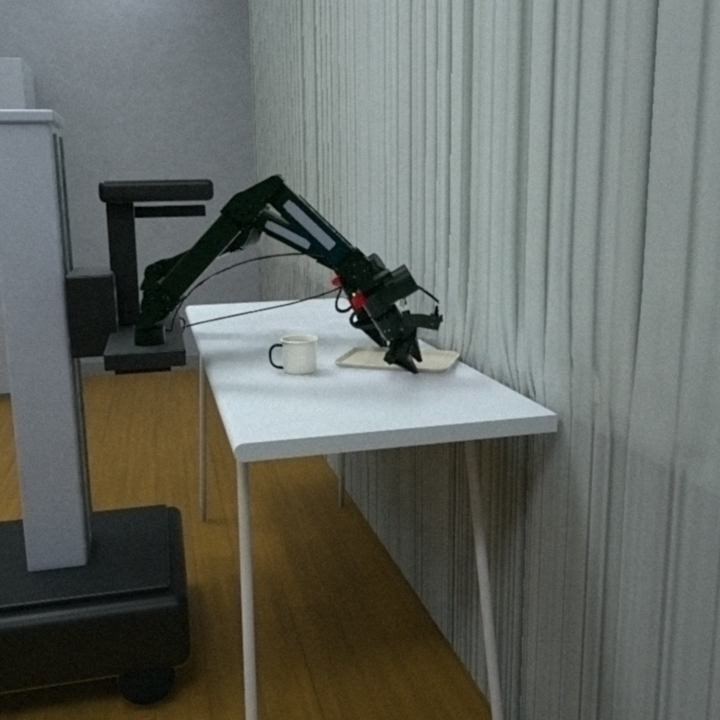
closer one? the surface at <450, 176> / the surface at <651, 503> the surface at <651, 503>
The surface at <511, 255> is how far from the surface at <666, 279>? 0.45 m
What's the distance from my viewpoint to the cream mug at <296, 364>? 1.60 m
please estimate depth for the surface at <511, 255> 1.46 m
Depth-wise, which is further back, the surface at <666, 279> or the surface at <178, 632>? the surface at <178, 632>
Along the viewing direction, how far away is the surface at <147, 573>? 1.74 m
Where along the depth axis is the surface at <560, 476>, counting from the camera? 1.35 m
